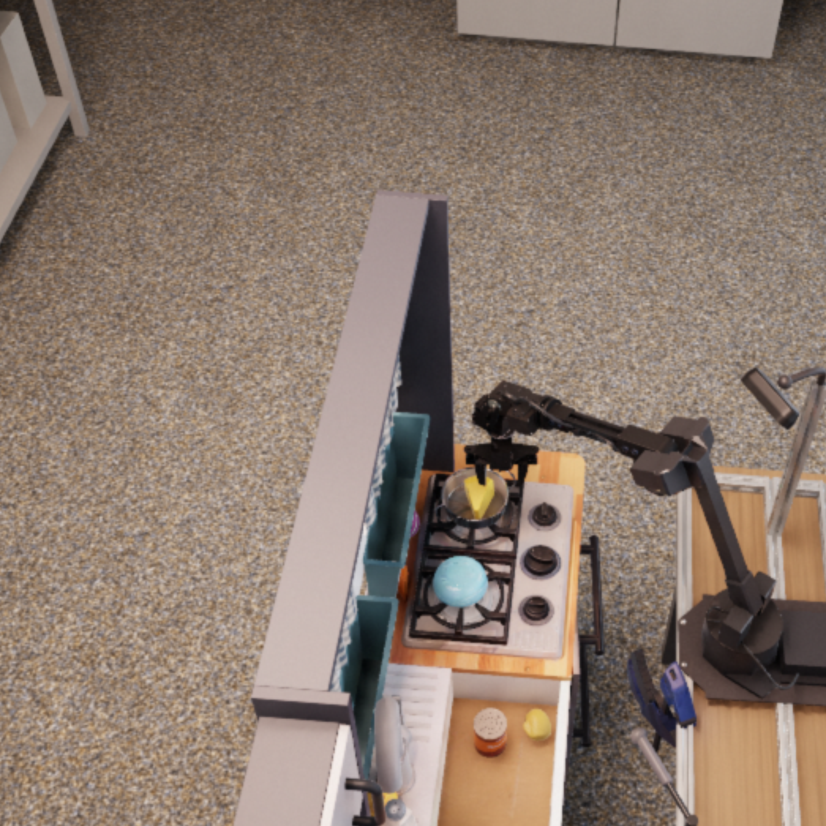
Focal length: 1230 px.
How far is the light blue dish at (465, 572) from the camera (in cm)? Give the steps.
True size: about 7.4 cm
Opposite edges: (433, 581), (487, 581)
Apparent size = 487 - 433 = 54 px
Distance from the camera = focal length * true size / apparent size = 1230 * 7.4 / 54 = 168.6 cm
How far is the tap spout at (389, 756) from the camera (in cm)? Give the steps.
True size: about 10.4 cm
Opposite edges: (385, 696), (392, 792)
Apparent size = sqrt((392 - 385)^2 + (792 - 696)^2) = 96 px
Distance from the camera = focal length * true size / apparent size = 1230 * 10.4 / 96 = 133.2 cm
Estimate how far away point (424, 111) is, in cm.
332.4
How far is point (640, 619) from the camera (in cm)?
232.9
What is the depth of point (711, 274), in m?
2.96
